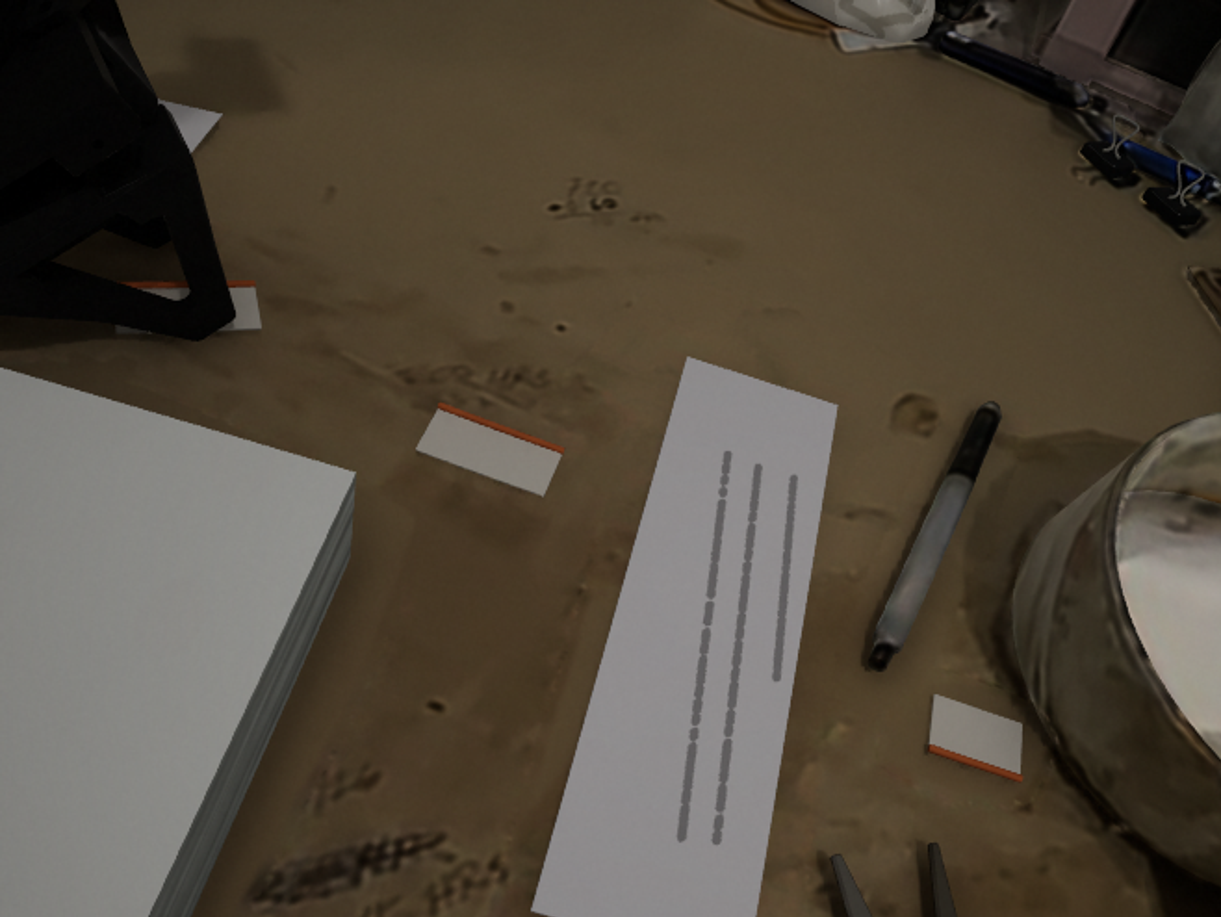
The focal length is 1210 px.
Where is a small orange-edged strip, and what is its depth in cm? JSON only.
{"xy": [444, 439], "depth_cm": 36.2}
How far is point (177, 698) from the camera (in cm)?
25.4
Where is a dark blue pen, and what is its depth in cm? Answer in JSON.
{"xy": [997, 62], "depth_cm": 59.1}
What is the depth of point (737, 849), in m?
0.307
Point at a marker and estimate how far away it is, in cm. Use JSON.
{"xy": [934, 544], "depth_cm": 37.9}
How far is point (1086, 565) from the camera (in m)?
0.332
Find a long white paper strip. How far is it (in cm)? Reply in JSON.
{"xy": [681, 626], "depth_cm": 34.4}
